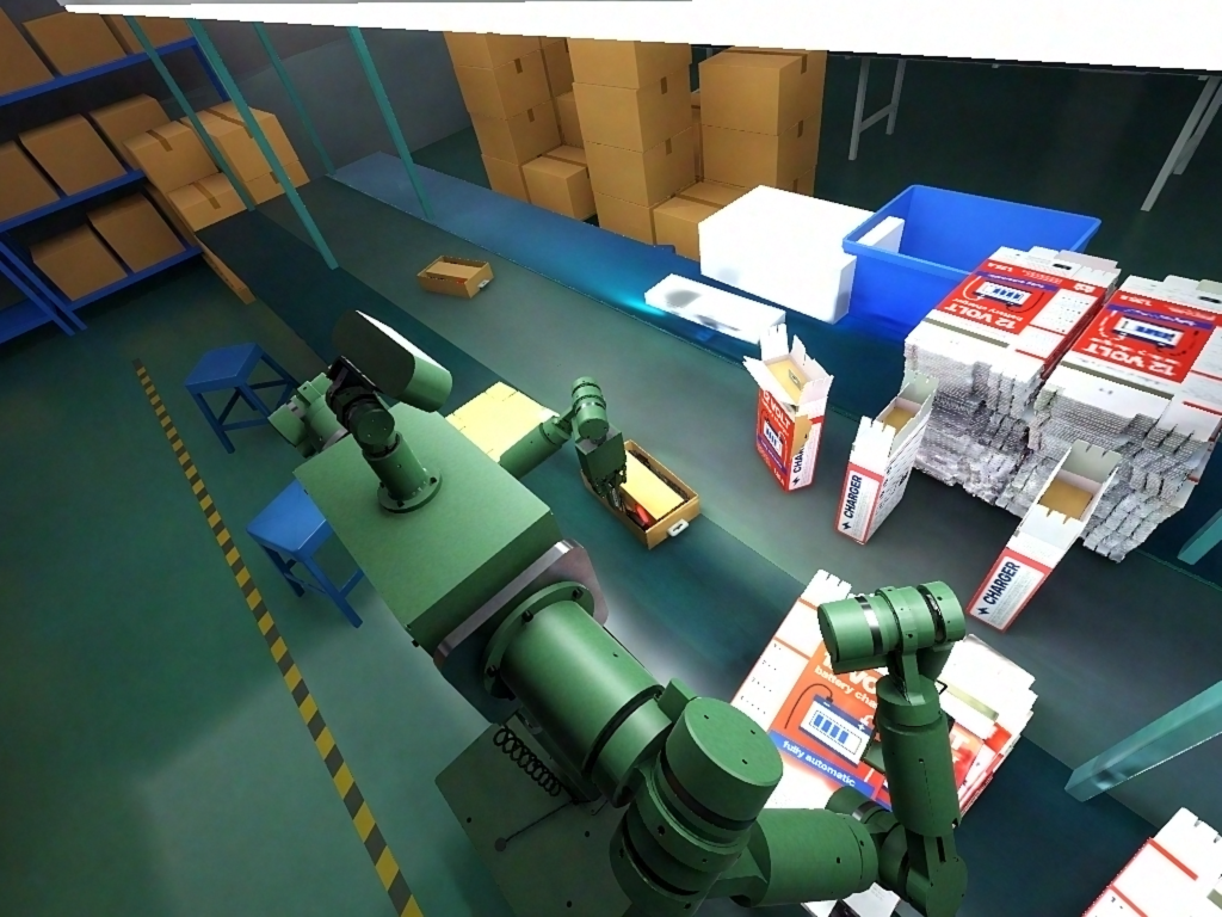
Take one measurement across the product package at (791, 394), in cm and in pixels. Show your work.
Physical size ≈ 38.1 cm
Edge pixels: (780, 325), (807, 485)
Size in the image = √((807 − 780)² + (485 − 325)²) = 162 px
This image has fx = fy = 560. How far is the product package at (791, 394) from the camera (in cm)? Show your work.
Depth = focal length × physical size / size in the image = 560 × 38.1 / 162 = 131.7 cm
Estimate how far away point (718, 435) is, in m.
1.499
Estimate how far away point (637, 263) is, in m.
2.171
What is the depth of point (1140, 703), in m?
0.934
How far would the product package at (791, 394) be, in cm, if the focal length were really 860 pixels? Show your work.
Depth = focal length × physical size / size in the image = 860 × 38.1 / 162 = 202.3 cm
